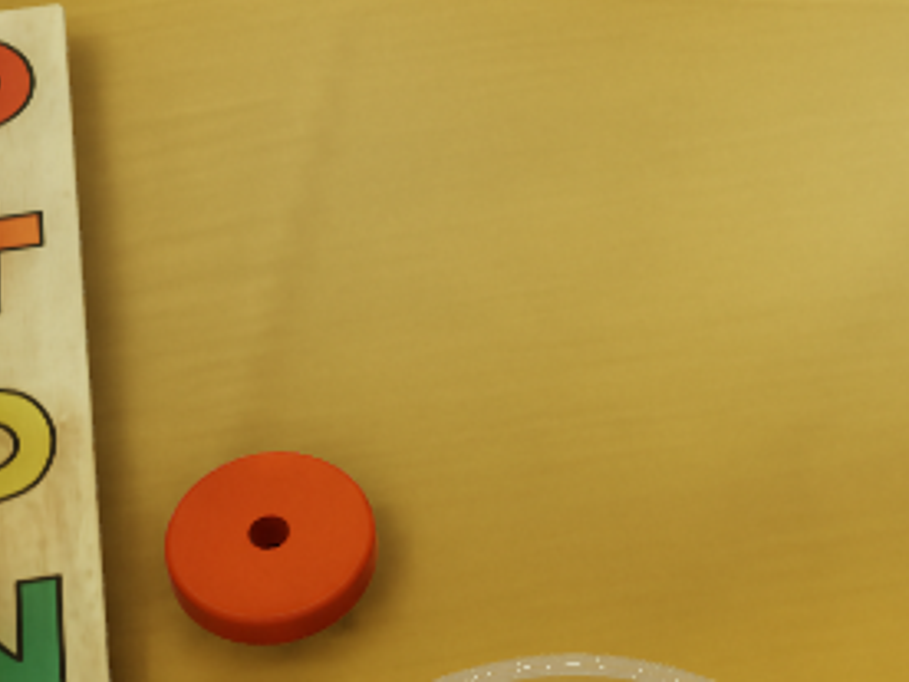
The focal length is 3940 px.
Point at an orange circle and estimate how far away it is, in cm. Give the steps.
Location: (278, 607)
Endpoints: (164, 548), (378, 548)
Size in the image = 378 - 164 = 214 px
Real size ≈ 3.8 cm
Depth = focal length · real size / size in the image = 3940 · 3.8 / 214 = 70.0 cm
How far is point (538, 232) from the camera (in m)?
0.775
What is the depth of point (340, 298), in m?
0.763
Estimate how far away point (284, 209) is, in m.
0.779
